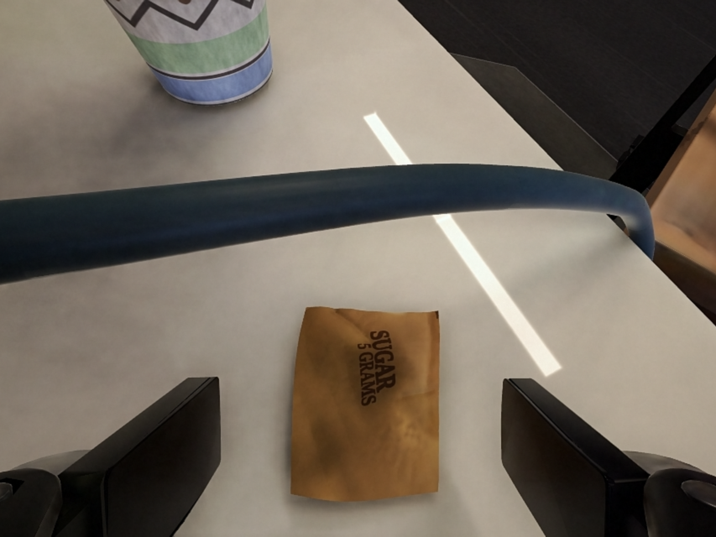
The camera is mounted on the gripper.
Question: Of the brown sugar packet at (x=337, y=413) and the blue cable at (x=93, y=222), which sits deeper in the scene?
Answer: As for the brown sugar packet at (x=337, y=413) and the blue cable at (x=93, y=222), the farther away is the brown sugar packet.

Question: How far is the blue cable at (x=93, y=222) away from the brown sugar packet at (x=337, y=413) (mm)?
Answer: Straight-line distance, the blue cable at (x=93, y=222) to the brown sugar packet at (x=337, y=413): 87 mm.

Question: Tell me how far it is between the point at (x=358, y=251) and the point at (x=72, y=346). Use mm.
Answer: The 3D distance between the point at (x=358, y=251) and the point at (x=72, y=346) comes to 104 mm.

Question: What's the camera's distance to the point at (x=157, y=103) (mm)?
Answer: The estimated depth of the point at (x=157, y=103) from the camera is 186 mm.

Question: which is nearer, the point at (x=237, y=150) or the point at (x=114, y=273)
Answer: Between the point at (x=237, y=150) and the point at (x=114, y=273), the one closer to the camera is the point at (x=114, y=273).

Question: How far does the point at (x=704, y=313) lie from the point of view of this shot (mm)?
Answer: In camera coordinates, the point at (x=704, y=313) has a depth of 246 mm.

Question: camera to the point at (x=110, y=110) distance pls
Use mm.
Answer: The z-distance from the camera to the point at (x=110, y=110) is 184 mm.

